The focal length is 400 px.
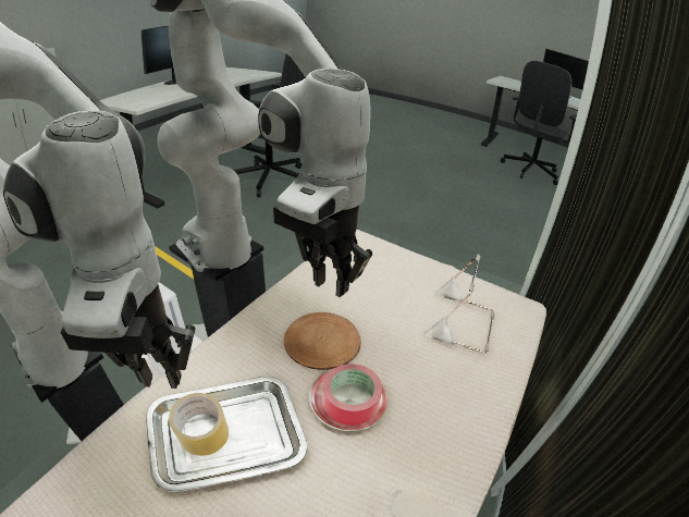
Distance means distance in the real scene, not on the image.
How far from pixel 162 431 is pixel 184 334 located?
0.302 meters

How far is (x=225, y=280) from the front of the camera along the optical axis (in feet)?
3.096

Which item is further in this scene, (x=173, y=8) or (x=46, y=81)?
(x=173, y=8)

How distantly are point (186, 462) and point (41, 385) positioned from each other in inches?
14.19

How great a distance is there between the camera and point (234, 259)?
0.955 m

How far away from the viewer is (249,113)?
0.820m

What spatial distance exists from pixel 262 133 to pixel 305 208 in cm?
14.7

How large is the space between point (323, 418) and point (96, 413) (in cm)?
51.8

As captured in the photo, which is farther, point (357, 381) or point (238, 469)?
point (357, 381)

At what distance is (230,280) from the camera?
958mm

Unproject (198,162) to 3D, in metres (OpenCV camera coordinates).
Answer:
(-0.303, -0.198, 0.769)

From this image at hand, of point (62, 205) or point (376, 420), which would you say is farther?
point (376, 420)

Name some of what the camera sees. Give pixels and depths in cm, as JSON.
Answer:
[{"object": "brown round woven coaster", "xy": [316, 342], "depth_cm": 78.6}, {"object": "silver metal tray", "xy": [266, 422], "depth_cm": 63.1}, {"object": "yellow tape", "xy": [200, 401], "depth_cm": 60.6}, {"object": "red tape", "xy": [348, 416], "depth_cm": 62.0}, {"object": "metal wire rack", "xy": [447, 290], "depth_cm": 91.0}, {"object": "round metal plate", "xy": [319, 411], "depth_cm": 65.5}]

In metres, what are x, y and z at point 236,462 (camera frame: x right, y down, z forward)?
(-0.174, 0.327, 0.565)

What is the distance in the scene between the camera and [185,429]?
602 millimetres

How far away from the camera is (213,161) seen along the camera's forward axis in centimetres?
79.4

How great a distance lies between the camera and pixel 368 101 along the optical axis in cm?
47.1

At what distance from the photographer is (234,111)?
2.581ft
